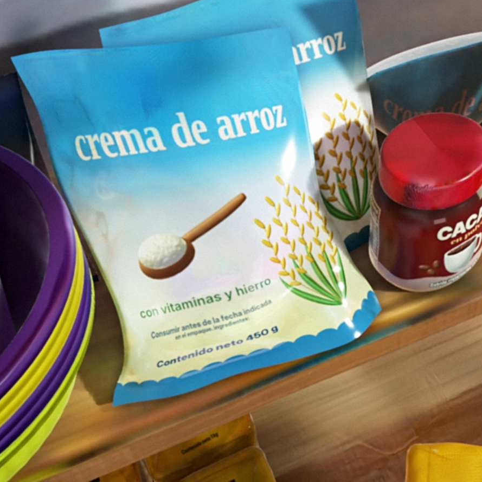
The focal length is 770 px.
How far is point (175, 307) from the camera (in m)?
0.488
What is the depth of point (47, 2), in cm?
55.4
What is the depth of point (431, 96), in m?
0.601
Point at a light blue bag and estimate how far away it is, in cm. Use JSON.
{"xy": [210, 262], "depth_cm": 49.2}
